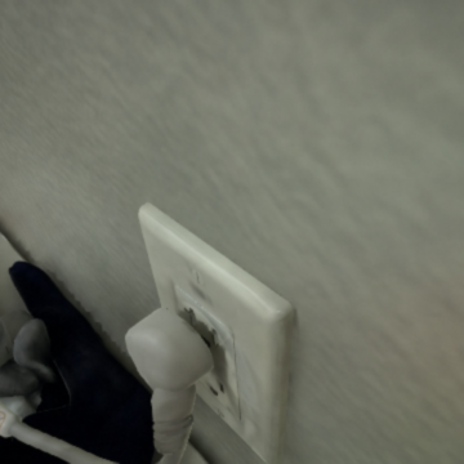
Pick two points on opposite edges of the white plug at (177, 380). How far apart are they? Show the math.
True size ≈ 4.4 cm
Opposite edges: (157, 309), (189, 421)
Size in pixels = √((189 - 157)² + (421 - 309)²) = 116 px
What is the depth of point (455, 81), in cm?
6.0
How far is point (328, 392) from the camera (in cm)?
13.3
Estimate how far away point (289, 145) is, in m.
0.090
